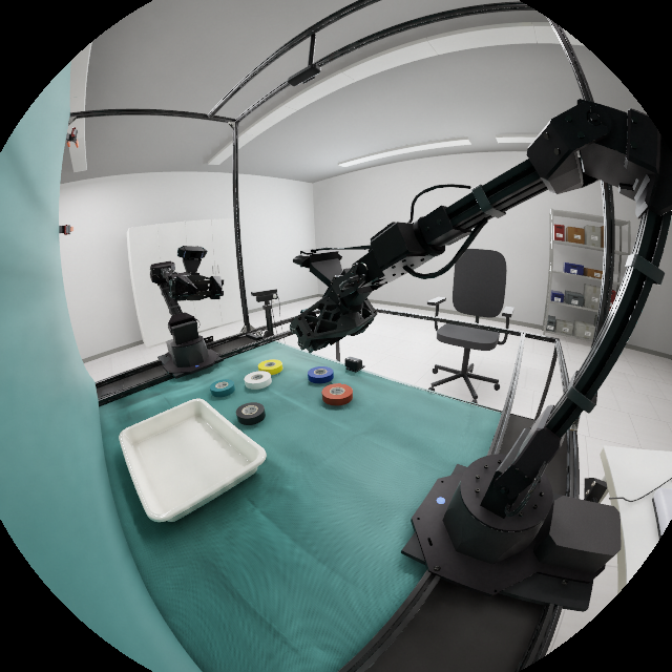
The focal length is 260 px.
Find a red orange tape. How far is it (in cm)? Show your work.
Pixel: (341, 389)
Edges: (322, 394), (352, 394)
Span in pixels = 352 − 322 = 30 px
Physical span ≈ 7.1 cm
Depth = focal length × physical span / span in pixels = 260 × 7.1 / 30 = 61.5 cm
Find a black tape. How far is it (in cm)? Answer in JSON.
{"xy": [247, 419], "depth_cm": 52.5}
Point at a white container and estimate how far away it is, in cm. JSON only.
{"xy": [200, 442], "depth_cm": 46.3}
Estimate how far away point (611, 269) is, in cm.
27.9
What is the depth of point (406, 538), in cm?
27.0
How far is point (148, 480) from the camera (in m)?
0.34
